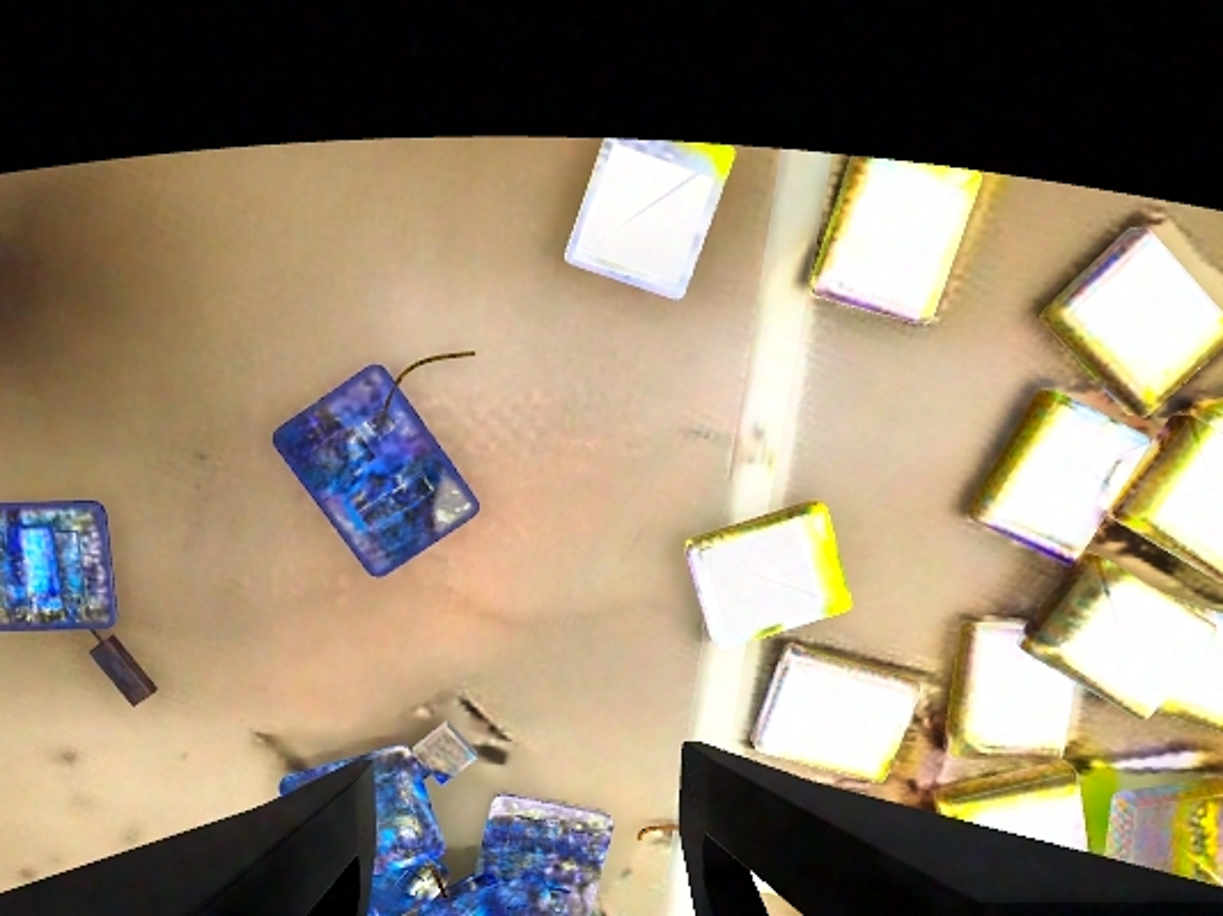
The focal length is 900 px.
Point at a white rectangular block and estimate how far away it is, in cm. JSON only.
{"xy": [1033, 501], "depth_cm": 19.7}
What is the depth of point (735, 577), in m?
0.199
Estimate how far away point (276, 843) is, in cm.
8.0
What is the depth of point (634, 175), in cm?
18.3
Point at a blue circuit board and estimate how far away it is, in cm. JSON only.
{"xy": [35, 552], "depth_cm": 20.0}
